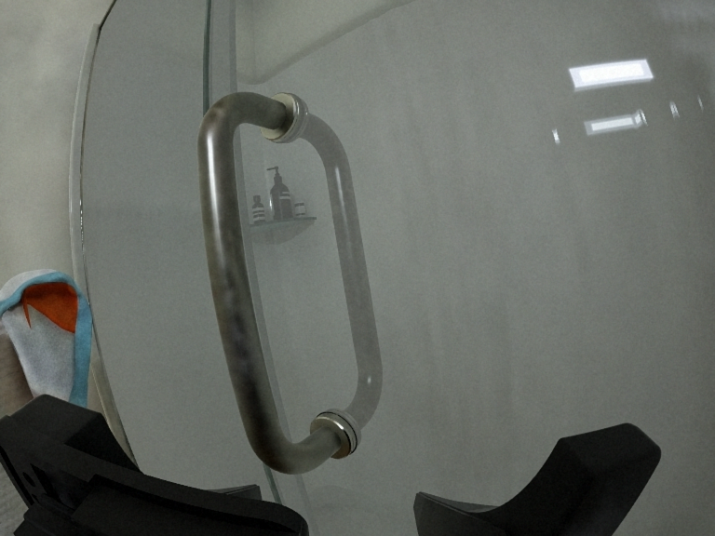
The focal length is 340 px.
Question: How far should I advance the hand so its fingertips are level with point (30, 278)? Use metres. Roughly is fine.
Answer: 0.16 m

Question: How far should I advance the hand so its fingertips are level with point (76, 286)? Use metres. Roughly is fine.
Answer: 0.21 m

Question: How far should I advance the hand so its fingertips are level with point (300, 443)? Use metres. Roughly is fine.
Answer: 0.04 m

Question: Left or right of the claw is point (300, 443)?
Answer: left

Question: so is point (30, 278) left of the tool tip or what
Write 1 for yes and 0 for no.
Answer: 1

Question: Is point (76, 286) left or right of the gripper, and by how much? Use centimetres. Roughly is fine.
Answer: 35 cm left

